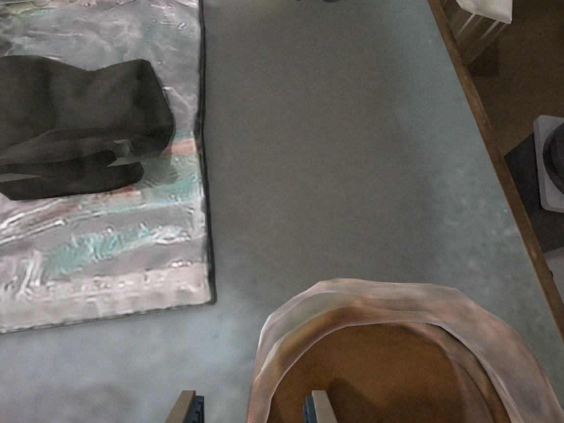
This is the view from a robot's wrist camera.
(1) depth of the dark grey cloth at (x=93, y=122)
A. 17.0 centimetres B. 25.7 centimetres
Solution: B.
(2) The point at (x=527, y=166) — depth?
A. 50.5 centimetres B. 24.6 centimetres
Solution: A.
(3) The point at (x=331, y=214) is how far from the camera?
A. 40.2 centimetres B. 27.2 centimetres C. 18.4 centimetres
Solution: B.
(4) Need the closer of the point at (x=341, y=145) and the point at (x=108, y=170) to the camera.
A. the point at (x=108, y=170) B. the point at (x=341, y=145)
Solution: A.
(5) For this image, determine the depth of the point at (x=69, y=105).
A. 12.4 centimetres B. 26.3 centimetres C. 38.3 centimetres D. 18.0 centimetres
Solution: B.
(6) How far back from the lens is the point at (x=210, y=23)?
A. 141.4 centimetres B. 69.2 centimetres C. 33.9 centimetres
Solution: C.
